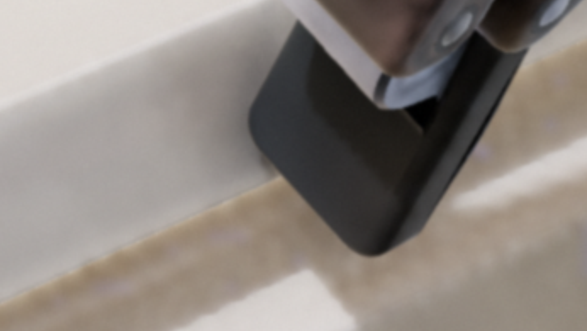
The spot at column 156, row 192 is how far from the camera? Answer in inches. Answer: 21.2
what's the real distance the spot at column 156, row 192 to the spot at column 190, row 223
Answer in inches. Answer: 0.7
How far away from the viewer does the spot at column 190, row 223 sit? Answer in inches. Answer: 21.8
